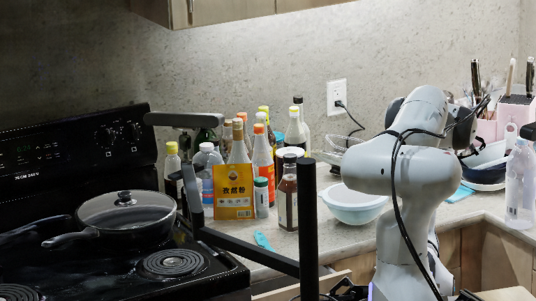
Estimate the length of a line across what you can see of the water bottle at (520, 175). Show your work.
Actual size ≈ 23.7 cm
Opposite edges: (519, 229), (521, 144)
Size in the image = √((521 - 519)² + (229 - 144)²) = 85 px
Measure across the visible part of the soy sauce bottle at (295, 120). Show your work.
Actual size ≈ 12.3 cm
Opposite edges: (295, 105), (295, 147)
Size in the image = 147 - 105 = 42 px
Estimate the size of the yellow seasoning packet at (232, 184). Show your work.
Actual size ≈ 16.6 cm
Opposite edges: (232, 163), (234, 220)
Size in the image = √((234 - 232)² + (220 - 163)²) = 57 px
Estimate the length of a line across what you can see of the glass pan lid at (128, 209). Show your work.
Actual size ≈ 26.9 cm
Opposite edges: (74, 213), (176, 206)
Size in the image = √((176 - 74)² + (213 - 206)²) = 102 px
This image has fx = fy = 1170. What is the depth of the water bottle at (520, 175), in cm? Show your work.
Depth = focal length × actual size / size in the image = 1170 × 23.7 / 85 = 326.2 cm
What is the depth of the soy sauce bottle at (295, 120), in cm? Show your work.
Depth = focal length × actual size / size in the image = 1170 × 12.3 / 42 = 342.6 cm
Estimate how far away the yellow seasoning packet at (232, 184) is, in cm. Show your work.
Depth = focal length × actual size / size in the image = 1170 × 16.6 / 57 = 340.7 cm
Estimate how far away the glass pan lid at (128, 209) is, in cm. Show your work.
Depth = focal length × actual size / size in the image = 1170 × 26.9 / 102 = 308.6 cm
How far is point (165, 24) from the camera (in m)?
3.074
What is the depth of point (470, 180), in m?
3.445
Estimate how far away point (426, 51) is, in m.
3.820
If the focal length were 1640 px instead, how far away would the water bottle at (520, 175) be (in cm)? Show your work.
Depth = focal length × actual size / size in the image = 1640 × 23.7 / 85 = 457.3 cm
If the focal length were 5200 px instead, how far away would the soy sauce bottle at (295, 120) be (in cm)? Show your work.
Depth = focal length × actual size / size in the image = 5200 × 12.3 / 42 = 1522.9 cm
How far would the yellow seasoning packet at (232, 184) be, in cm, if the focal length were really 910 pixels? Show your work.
Depth = focal length × actual size / size in the image = 910 × 16.6 / 57 = 265.0 cm
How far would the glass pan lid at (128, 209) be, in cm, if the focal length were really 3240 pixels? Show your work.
Depth = focal length × actual size / size in the image = 3240 × 26.9 / 102 = 854.5 cm
